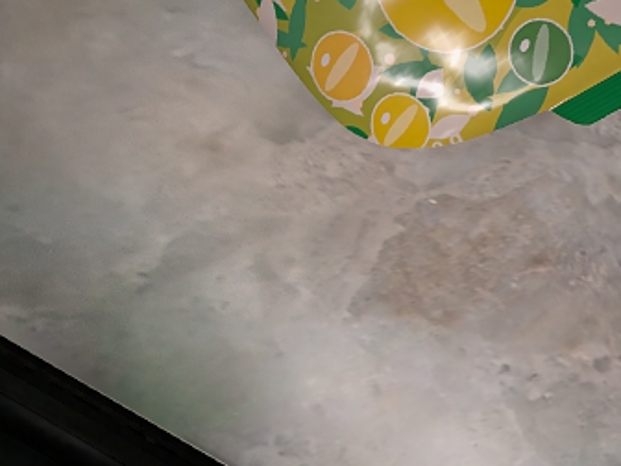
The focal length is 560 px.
**Question:** How far away does point (547,444) sit from the point where this was shot?
[A] 15.9 centimeters
[B] 8.3 centimeters
**Answer:** A

**Question:** Taking depth into account, what's the distance between point (547,444) and point (438,394)?
[A] 6.8 centimeters
[B] 13.4 centimeters
[C] 3.4 centimeters
[D] 1.7 centimeters
**Answer:** C

**Question:** Measure point (575,60) to point (226,309), straight line.
[A] 12.8 centimeters
[B] 9.0 centimeters
[C] 6.4 centimeters
**Answer:** A

**Question:** Can you tell how far point (438,394) is from the camera?
[A] 9.9 centimeters
[B] 16.6 centimeters
**Answer:** B

**Question:** What's the depth to point (158,418)?
[A] 11.2 centimeters
[B] 18.7 centimeters
[C] 6.7 centimeters
**Answer:** B

**Question:** Is the camera more than 12 centimeters away from point (361,254)?
[A] Yes
[B] No
**Answer:** A

